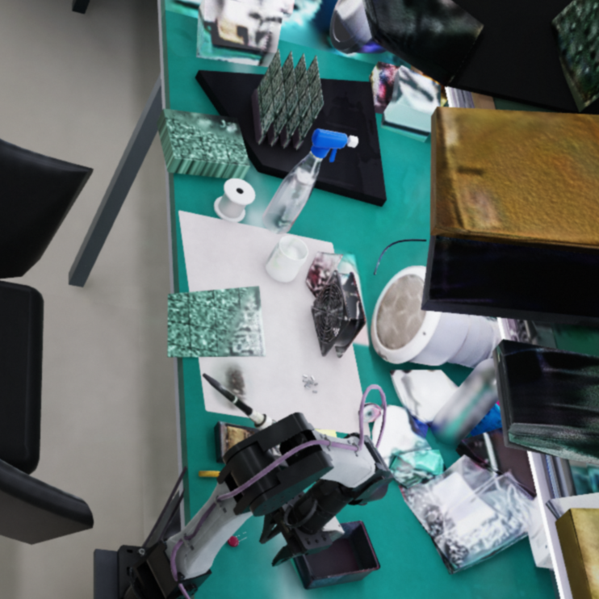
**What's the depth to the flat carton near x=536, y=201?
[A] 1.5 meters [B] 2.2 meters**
[B] 2.2 meters

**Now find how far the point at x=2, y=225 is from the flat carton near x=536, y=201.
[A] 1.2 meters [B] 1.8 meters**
[A] 1.2 meters

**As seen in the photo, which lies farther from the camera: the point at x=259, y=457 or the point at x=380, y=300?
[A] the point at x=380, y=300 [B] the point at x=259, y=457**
[A] the point at x=380, y=300

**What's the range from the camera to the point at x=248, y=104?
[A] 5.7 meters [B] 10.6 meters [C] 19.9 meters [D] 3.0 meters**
[D] 3.0 meters

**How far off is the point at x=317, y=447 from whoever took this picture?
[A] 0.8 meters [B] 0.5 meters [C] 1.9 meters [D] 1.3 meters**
[C] 1.9 meters

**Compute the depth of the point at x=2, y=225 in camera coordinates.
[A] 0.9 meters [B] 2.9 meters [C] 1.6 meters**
[B] 2.9 meters

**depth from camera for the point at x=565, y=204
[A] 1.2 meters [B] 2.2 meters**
[B] 2.2 meters

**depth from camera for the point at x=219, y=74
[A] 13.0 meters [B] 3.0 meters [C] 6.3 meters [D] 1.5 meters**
[B] 3.0 meters

